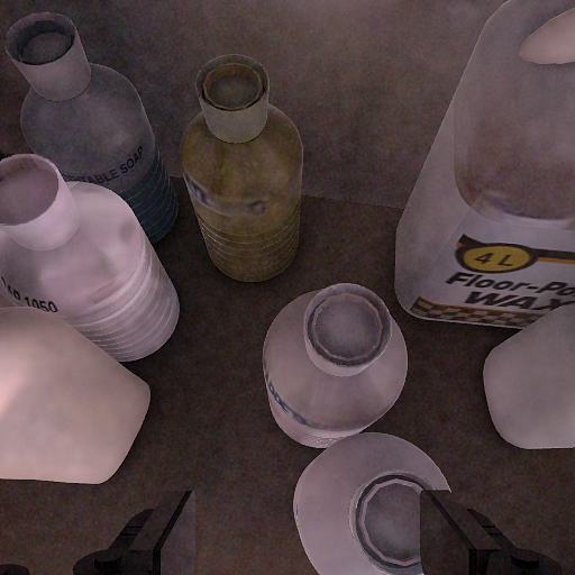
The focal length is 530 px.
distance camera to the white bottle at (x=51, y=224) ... 11.0 in
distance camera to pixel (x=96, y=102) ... 13.7 in
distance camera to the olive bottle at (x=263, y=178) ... 13.5 in
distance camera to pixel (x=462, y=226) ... 12.1 in
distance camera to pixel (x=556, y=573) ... 3.7 in
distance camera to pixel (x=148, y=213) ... 17.8 in
